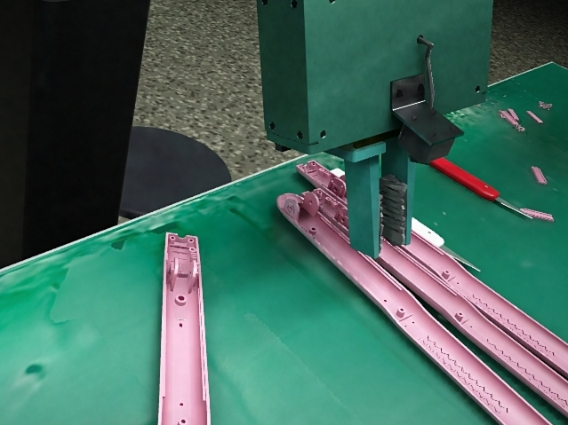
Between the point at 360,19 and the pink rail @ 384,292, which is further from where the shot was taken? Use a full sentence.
Checking the pink rail @ 384,292 against the point at 360,19, the farther from the camera turns out to be the pink rail @ 384,292.

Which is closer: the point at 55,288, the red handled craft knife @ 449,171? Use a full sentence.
Comparing the point at 55,288 and the red handled craft knife @ 449,171, the smaller distance from the camera belongs to the point at 55,288.

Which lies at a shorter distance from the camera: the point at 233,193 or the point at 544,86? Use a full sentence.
Between the point at 233,193 and the point at 544,86, the one more in the foreground is the point at 233,193.

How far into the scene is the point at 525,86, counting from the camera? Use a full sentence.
Looking through the camera, the point at 525,86 is about 95.9 cm away.

